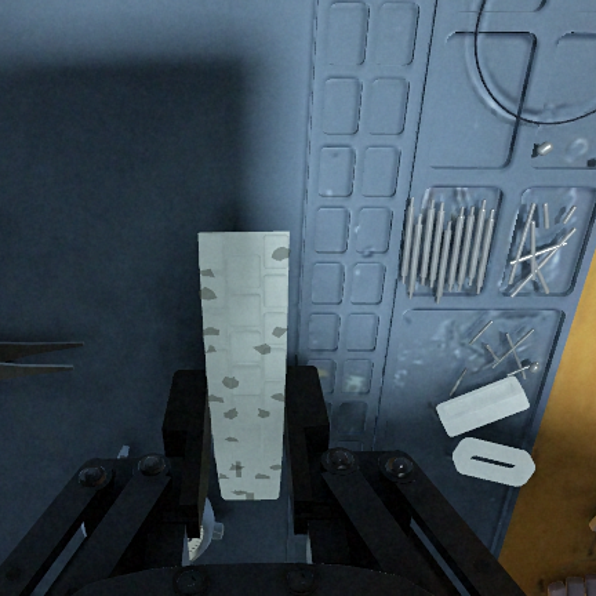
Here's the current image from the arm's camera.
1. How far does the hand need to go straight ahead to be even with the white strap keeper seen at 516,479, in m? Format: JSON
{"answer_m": 0.007}
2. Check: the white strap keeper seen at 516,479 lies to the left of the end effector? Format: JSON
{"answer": false}
